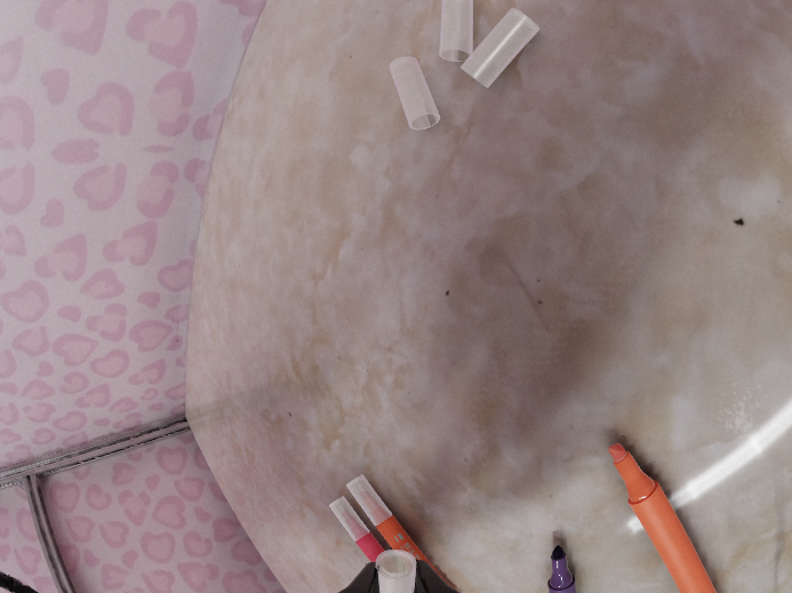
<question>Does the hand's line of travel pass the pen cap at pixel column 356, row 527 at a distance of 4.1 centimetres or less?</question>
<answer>nope</answer>
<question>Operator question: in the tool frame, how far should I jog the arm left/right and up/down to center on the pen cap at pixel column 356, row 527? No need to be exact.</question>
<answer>3 centimetres to the left, 6 centimetres down</answer>
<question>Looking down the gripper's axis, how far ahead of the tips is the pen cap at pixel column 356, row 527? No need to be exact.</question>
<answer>approximately 14 centimetres</answer>
